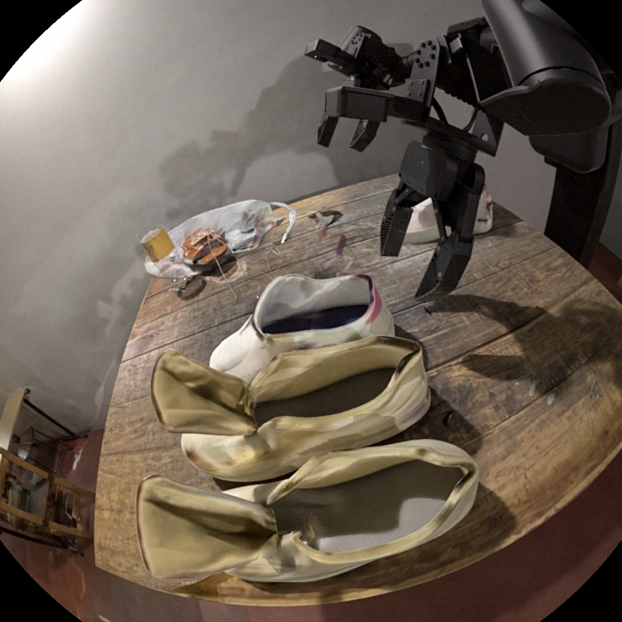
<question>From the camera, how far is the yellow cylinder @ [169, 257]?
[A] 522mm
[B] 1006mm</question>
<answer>A</answer>
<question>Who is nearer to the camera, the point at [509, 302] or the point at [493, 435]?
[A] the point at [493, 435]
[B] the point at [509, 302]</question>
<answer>A</answer>
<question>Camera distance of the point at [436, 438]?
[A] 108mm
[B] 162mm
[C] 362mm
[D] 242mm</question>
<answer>D</answer>
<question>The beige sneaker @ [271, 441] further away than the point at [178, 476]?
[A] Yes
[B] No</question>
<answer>B</answer>
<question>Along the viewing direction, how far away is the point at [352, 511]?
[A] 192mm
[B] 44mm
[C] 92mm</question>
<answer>A</answer>
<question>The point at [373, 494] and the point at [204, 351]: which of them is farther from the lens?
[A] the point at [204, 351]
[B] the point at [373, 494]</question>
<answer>A</answer>
